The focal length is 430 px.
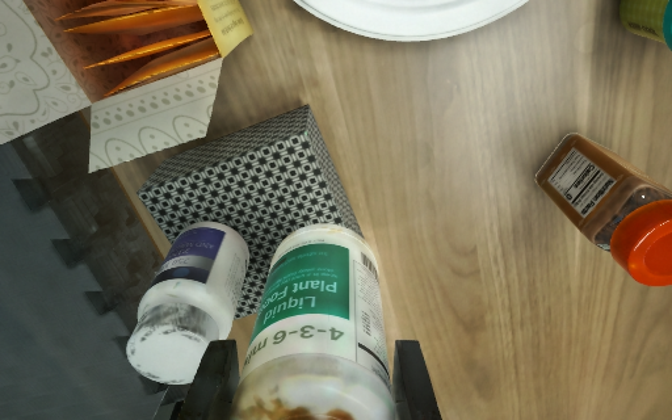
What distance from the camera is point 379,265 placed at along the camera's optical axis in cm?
35.2

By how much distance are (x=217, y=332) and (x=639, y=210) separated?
21.9cm

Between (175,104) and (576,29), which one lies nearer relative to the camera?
(175,104)

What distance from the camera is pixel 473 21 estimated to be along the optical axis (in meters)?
0.242

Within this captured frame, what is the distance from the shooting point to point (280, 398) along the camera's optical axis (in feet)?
0.324

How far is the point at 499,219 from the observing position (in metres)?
0.331

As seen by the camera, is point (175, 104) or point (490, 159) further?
point (490, 159)

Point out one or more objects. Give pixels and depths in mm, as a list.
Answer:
- tea sachet (169,64): 201 mm
- white bottle (194,257): 226 mm
- red lid spice bottle (588,204): 252 mm

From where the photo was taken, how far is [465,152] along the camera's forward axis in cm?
30.3

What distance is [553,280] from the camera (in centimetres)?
36.0

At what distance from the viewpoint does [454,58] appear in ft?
0.891

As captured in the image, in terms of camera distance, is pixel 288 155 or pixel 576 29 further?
pixel 576 29

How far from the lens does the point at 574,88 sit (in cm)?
28.1

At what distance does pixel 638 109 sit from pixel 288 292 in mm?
284

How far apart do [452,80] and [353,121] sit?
6.8cm

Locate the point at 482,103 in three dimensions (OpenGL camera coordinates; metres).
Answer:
(0.097, 0.071, -0.286)

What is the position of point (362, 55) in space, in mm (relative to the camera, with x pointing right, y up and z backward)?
(17, 96, -270)

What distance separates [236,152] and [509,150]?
187 mm
